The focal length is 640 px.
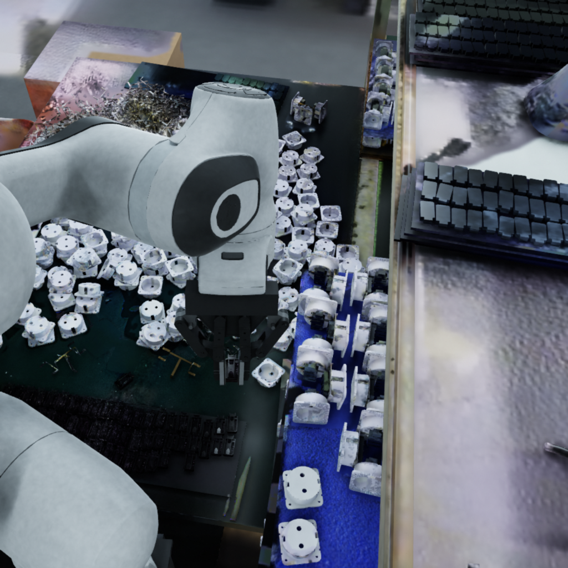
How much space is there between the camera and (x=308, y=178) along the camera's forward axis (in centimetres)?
151.2

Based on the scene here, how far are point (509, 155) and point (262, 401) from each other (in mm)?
577

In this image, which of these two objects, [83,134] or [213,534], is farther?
[213,534]

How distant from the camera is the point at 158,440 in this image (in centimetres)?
107.5

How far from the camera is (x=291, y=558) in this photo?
2.372 ft

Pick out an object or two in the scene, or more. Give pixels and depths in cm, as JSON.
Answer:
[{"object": "white socket block", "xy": [303, 247], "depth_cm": 132.8}, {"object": "socket assembly", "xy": [318, 270], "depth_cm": 94.1}]

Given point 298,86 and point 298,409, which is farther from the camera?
point 298,86

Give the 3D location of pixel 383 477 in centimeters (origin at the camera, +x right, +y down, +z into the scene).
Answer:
(10.3, 20.2, 67.1)

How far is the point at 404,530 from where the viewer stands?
0.597 meters

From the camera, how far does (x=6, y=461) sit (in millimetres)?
545

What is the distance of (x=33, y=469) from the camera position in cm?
54.1

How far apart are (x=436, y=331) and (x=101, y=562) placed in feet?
1.414

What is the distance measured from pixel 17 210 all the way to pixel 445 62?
888 millimetres

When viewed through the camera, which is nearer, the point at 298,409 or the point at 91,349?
the point at 298,409

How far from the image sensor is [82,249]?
1278mm

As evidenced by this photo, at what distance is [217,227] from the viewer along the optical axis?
0.537 meters

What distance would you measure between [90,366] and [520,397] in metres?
0.775

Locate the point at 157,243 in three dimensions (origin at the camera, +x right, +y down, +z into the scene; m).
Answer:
(-0.107, -0.034, 0.545)
